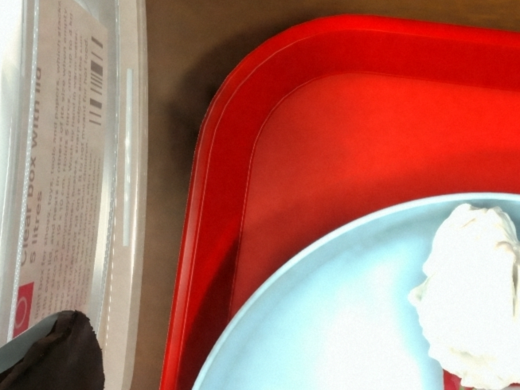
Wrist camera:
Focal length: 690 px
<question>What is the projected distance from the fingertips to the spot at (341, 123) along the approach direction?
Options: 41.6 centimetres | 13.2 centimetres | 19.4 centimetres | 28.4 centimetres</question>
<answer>13.2 centimetres</answer>
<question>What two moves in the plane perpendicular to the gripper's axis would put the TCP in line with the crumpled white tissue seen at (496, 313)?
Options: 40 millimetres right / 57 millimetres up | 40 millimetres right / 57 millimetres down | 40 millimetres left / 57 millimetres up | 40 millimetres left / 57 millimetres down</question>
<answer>40 millimetres right / 57 millimetres down</answer>
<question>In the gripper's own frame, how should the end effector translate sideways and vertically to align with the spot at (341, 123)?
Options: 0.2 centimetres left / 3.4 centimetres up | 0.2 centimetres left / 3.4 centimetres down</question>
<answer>0.2 centimetres left / 3.4 centimetres down</answer>
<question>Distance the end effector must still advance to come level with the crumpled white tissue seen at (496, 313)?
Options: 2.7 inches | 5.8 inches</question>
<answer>2.7 inches</answer>
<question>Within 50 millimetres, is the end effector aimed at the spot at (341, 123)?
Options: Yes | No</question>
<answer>Yes</answer>
